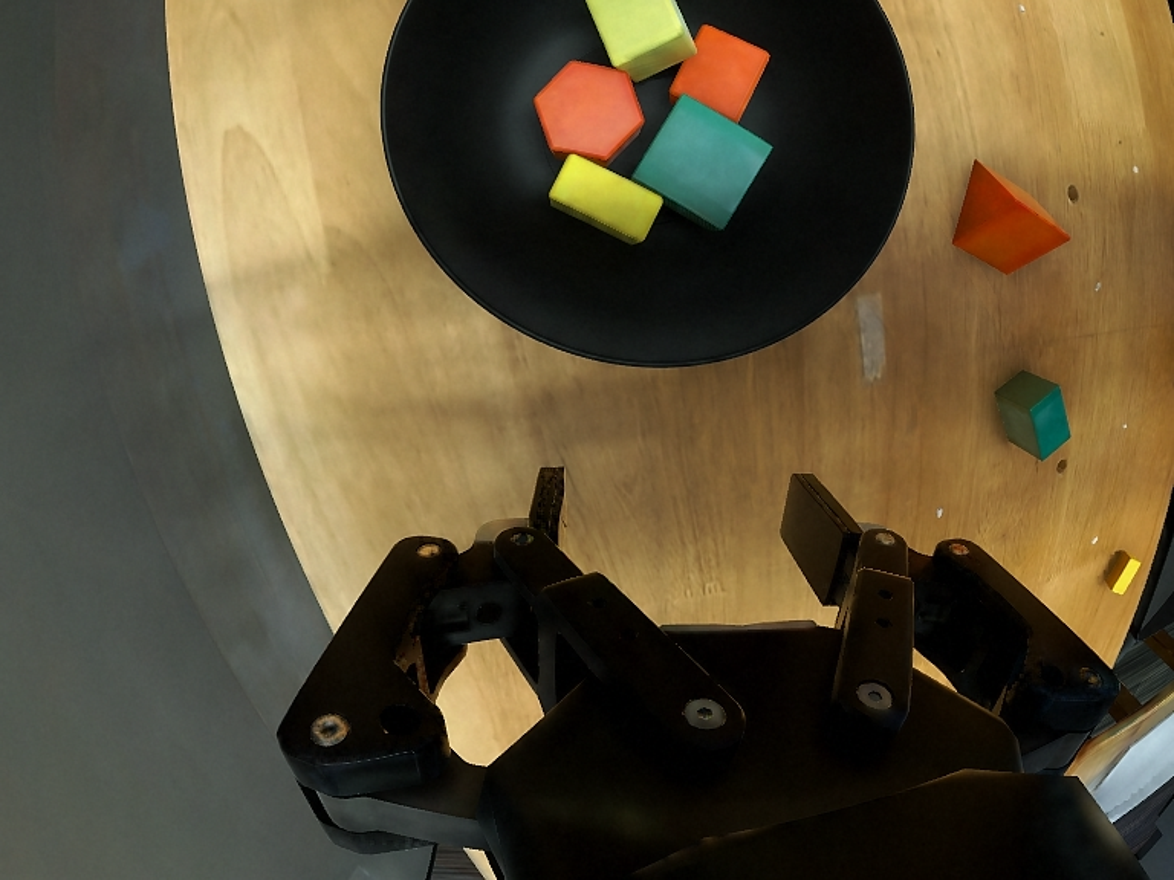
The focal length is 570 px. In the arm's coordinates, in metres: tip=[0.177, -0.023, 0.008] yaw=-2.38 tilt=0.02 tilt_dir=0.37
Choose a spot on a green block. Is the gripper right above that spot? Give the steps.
Green block: pixel (693, 144)
Going straight down, the gripper lands at: (647, 404)
Error right in the picture ≈ 0.007 m
Error up in the picture ≈ 0.108 m
Picture right, in the arm's axes = (cos(yaw), sin(yaw)) = (cos(-2.38), sin(-2.38)) = (-0.724, -0.690)
Picture up, in the arm's axes = (-sin(yaw), cos(yaw)) = (0.690, -0.724)
Move = error right * picture right + error up * picture up = 0.007 * (-0.724, -0.690) + 0.108 * (0.690, -0.724) = (0.069, -0.083) m
Target = tip + move = (0.177, -0.023) + (0.069, -0.083) = (0.246, -0.106) m
Length of the move = sqrt(0.069^2 + (-0.083)^2) = 0.108 m
Lined up (within 0.02 m)? 0.108 >= 0.02, so no
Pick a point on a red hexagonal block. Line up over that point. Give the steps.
Red hexagonal block: pixel (587, 100)
Going straight down, the gripper lands at: (647, 404)
Error right in the picture ≈ -0.030 m
Error up in the picture ≈ 0.122 m
Picture right, in the arm's axes = (cos(yaw), sin(yaw)) = (cos(-2.38), sin(-2.38)) = (-0.724, -0.690)
Picture up, in the arm's axes = (-sin(yaw), cos(yaw)) = (0.690, -0.724)
Move = error right * picture right + error up * picture up = -0.030 * (-0.724, -0.690) + 0.122 * (0.690, -0.724) = (0.106, -0.068) m
Target = tip + move = (0.177, -0.023) + (0.106, -0.068) = (0.283, -0.091) m
Length of the move = sqrt(0.106^2 + (-0.068)^2) = 0.126 m
Lined up before moving (within 0.02 m)? 0.126 >= 0.02, so no
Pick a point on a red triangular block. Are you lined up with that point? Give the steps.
Red triangular block: pixel (1015, 228)
Going straight down, the gripper lands at: (647, 404)
Error right in the picture ≈ 0.158 m
Error up in the picture ≈ 0.099 m
Picture right, in the arm's axes = (cos(yaw), sin(yaw)) = (cos(-2.38), sin(-2.38)) = (-0.724, -0.690)
Picture up, in the arm's axes = (-sin(yaw), cos(yaw)) = (0.690, -0.724)
Move = error right * picture right + error up * picture up = 0.158 * (-0.724, -0.690) + 0.099 * (0.690, -0.724) = (-0.046, -0.181) m
Target = tip + move = (0.177, -0.023) + (-0.046, -0.181) = (0.131, -0.204) m
Length of the move = sqrt((-0.046)^2 + (-0.181)^2) = 0.187 m
Lined up (within 0.02 m)? 0.187 >= 0.02, so no
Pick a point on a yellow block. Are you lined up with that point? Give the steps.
Yellow block: pixel (575, 179)
Going straight down, the gripper lands at: (647, 404)
Error right in the picture ≈ -0.034 m
Error up in the picture ≈ 0.092 m
Picture right, in the arm's axes = (cos(yaw), sin(yaw)) = (cos(-2.38), sin(-2.38)) = (-0.724, -0.690)
Picture up, in the arm's axes = (-sin(yaw), cos(yaw)) = (0.690, -0.724)
Move = error right * picture right + error up * picture up = -0.034 * (-0.724, -0.690) + 0.092 * (0.690, -0.724) = (0.088, -0.043) m
Target = tip + move = (0.177, -0.023) + (0.088, -0.043) = (0.265, -0.066) m
Length of the move = sqrt(0.088^2 + (-0.043)^2) = 0.098 m
Lined up (within 0.02 m)? 0.098 >= 0.02, so no
